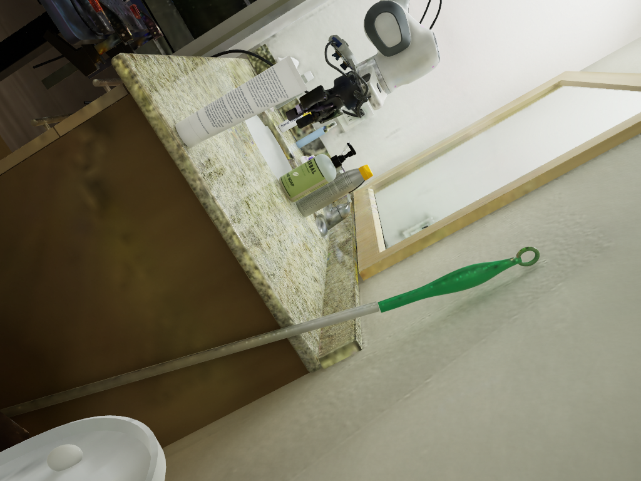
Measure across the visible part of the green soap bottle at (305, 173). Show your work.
Real span ~ 6.8 cm
Edges: (300, 164), (315, 190)
Span in pixels = sqrt((315 - 300)**2 + (190 - 164)**2) = 30 px
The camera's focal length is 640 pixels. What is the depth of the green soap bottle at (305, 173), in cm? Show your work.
Distance from the camera = focal length * real span / span in pixels = 640 * 6.8 / 30 = 145.1 cm
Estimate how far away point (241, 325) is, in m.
1.030
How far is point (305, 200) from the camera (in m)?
1.527
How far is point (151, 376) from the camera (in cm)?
106.1
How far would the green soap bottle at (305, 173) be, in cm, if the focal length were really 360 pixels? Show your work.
Distance from the camera = focal length * real span / span in pixels = 360 * 6.8 / 30 = 81.6 cm
